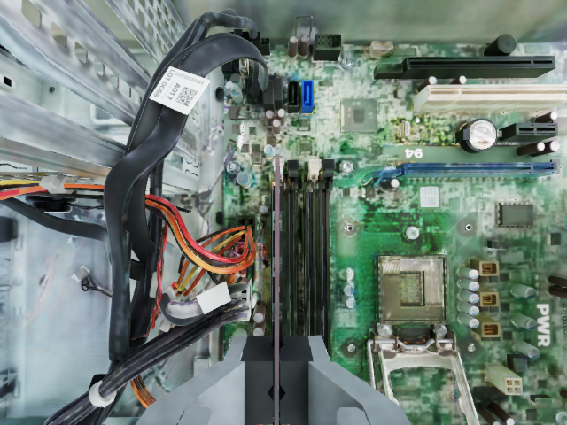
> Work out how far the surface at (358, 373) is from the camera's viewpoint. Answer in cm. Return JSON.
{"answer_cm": 14.1}
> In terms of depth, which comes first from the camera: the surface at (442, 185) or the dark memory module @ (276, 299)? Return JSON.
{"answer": "dark memory module @ (276, 299)"}
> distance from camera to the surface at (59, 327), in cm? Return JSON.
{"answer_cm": 15.4}
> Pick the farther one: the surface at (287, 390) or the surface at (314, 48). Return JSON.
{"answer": "surface at (314, 48)"}
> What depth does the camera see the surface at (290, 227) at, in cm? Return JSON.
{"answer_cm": 13.7}
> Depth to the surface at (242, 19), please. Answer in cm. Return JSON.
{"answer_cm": 11.0}
